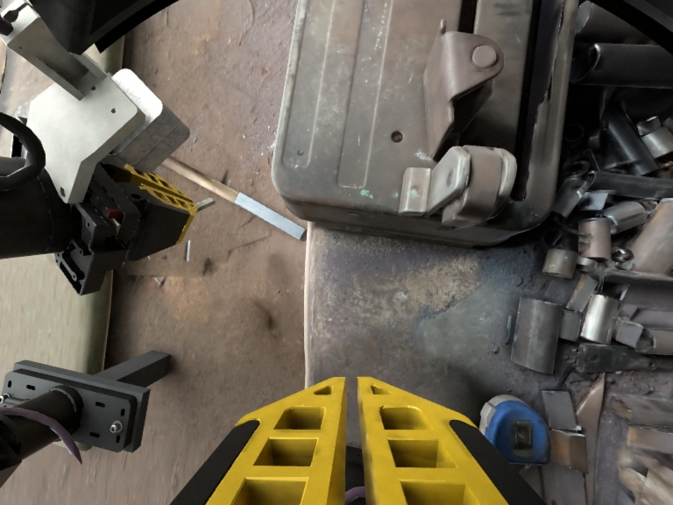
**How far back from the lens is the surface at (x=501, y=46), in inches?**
8.7 inches

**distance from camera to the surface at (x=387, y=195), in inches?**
8.9 inches

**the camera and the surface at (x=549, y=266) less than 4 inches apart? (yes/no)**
No

